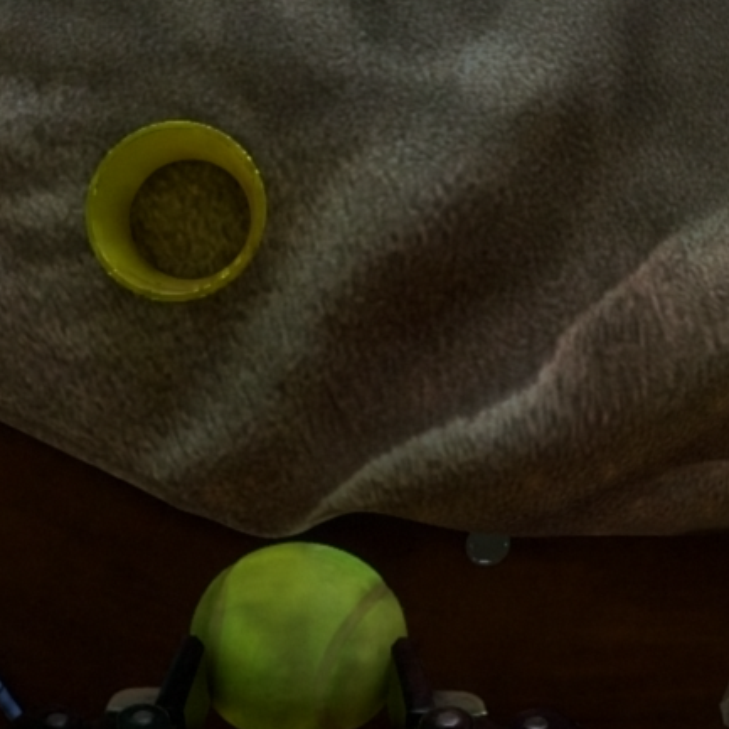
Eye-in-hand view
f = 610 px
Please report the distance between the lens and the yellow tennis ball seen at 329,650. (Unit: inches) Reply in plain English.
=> Somewhere near 5.8 in.
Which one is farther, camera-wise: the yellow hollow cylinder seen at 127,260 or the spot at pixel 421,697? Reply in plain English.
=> the yellow hollow cylinder seen at 127,260
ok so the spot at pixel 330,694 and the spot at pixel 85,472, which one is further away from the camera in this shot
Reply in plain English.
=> The spot at pixel 85,472 is the more distant one.
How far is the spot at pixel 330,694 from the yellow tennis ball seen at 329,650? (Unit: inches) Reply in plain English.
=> Just about 0.5 in.
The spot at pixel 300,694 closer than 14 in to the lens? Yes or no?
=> yes
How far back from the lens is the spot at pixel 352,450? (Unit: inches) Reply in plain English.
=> About 8.4 in.
